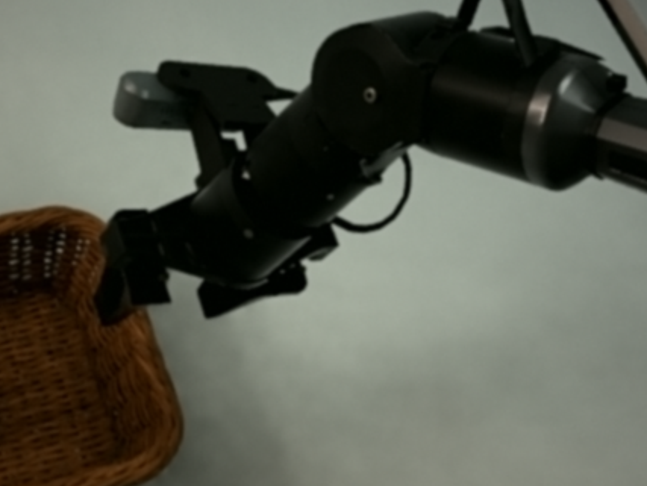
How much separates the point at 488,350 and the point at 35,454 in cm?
34.7

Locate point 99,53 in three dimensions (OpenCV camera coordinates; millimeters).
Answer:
(-178, -151, 931)

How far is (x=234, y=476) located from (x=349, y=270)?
19.3 centimetres

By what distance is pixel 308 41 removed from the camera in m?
1.007

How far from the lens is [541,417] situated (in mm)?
873

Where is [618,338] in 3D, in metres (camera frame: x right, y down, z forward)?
(0.233, 0.075, 0.935)

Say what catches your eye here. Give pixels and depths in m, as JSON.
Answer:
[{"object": "brown wicker basket", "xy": [131, 350], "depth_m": 0.744}]

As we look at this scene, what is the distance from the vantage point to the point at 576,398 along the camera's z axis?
89.2cm

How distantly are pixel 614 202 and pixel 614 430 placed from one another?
0.720 feet

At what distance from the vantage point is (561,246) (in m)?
0.969

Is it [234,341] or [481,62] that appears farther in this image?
[234,341]

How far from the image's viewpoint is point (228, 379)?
811 mm

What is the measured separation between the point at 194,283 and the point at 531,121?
1.378ft

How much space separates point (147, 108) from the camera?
2.023ft

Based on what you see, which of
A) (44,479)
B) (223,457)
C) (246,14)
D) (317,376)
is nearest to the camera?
(44,479)

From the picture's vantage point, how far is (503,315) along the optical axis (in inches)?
35.95

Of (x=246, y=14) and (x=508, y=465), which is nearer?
(x=508, y=465)

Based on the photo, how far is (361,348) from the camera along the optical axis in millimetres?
857
